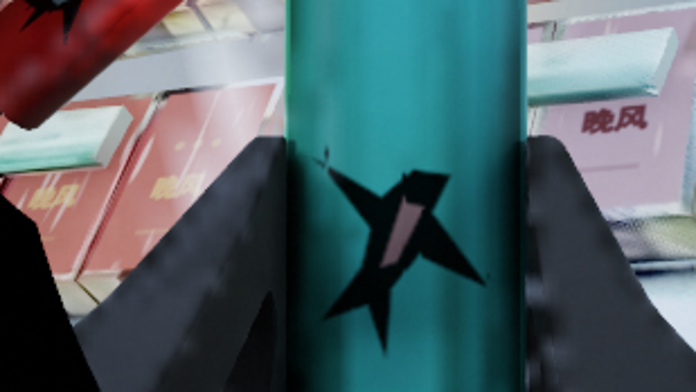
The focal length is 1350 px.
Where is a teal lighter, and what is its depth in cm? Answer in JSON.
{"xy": [429, 314], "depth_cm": 12.5}
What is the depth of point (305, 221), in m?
0.125
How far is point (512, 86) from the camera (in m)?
0.126
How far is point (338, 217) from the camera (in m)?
0.125
